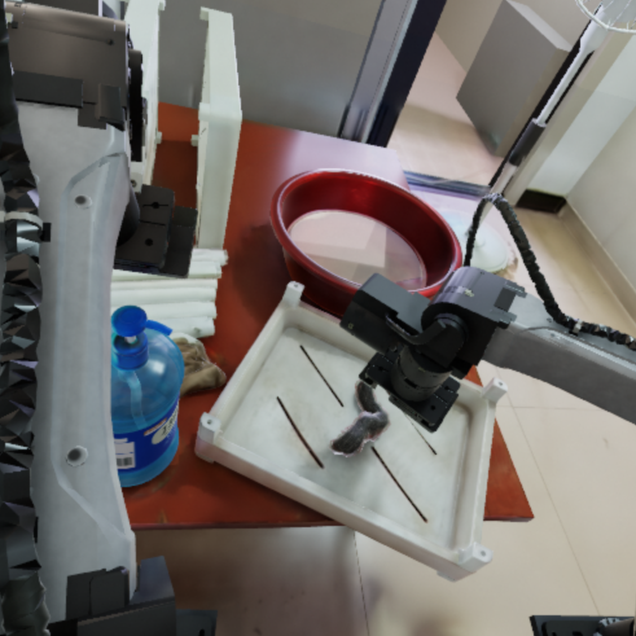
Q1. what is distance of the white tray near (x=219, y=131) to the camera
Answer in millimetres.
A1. 688 mm

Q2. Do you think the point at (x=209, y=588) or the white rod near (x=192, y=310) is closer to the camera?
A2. the white rod near (x=192, y=310)

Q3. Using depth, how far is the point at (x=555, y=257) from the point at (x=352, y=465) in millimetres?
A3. 1847 mm

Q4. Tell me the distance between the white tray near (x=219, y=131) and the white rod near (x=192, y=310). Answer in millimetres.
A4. 281 mm

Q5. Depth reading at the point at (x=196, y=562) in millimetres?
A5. 1020 mm

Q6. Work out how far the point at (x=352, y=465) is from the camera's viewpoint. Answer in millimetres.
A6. 689 mm

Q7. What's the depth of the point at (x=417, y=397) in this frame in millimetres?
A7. 547 mm

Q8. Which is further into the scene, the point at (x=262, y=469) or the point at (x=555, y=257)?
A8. the point at (x=555, y=257)

